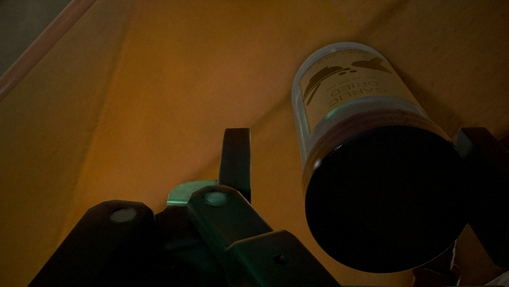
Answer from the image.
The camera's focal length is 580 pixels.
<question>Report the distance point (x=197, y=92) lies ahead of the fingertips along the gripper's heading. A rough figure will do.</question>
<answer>7 centimetres</answer>
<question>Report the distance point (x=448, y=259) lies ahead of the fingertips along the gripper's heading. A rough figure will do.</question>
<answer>5 centimetres</answer>
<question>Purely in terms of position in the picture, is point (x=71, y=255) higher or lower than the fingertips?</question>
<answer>Lower</answer>
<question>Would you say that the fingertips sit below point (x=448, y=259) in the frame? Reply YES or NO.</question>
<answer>NO</answer>
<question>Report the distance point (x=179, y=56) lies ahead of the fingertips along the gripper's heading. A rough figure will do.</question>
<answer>7 centimetres</answer>
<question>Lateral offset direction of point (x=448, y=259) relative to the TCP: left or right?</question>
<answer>Right</answer>
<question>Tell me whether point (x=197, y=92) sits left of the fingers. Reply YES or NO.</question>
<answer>YES</answer>
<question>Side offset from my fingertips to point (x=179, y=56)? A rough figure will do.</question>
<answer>Left by 6 centimetres</answer>
